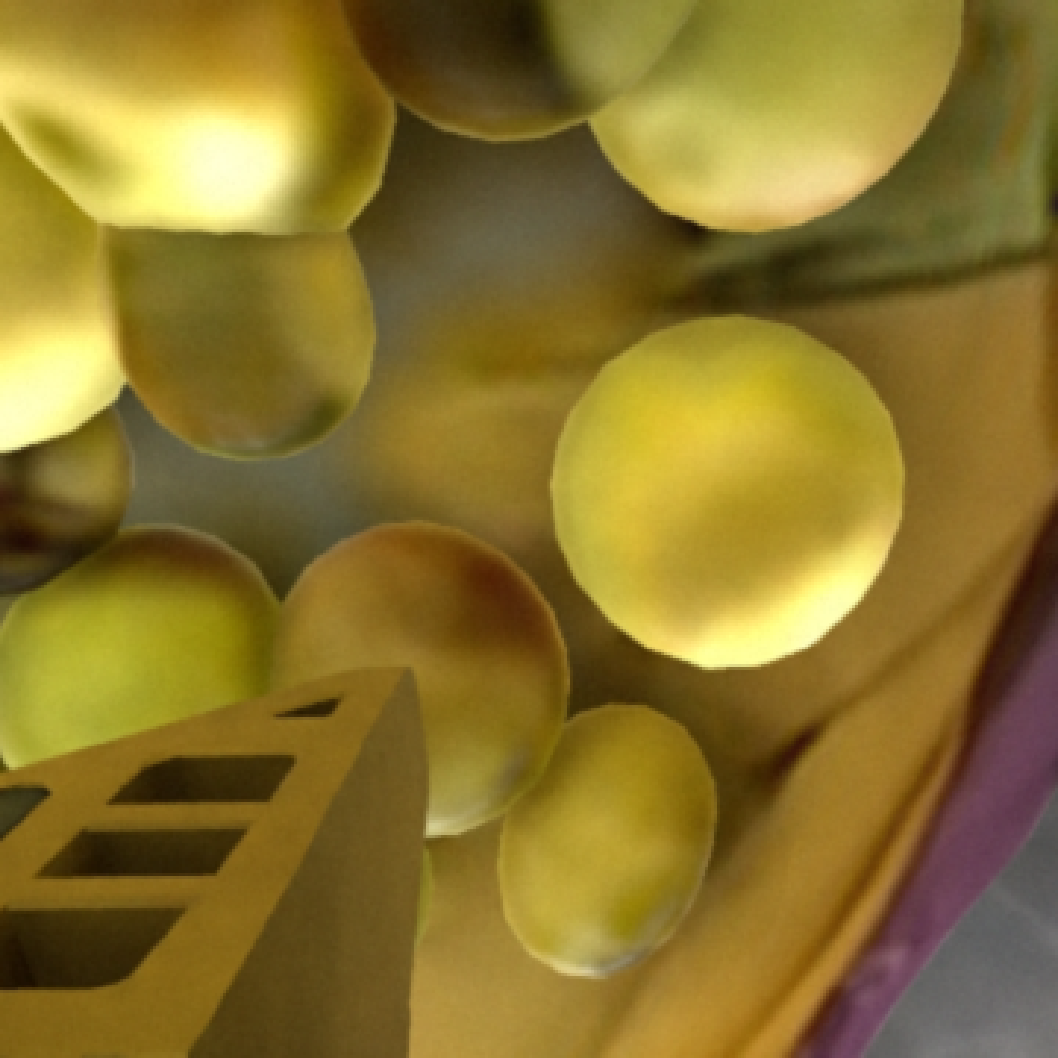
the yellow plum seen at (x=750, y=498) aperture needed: 39 millimeters.
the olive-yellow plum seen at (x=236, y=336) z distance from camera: 133 millimeters.
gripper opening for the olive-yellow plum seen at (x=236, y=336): 23 millimeters.
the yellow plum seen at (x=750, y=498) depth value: 155 millimeters.
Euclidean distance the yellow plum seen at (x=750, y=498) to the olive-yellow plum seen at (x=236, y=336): 53 millimeters.
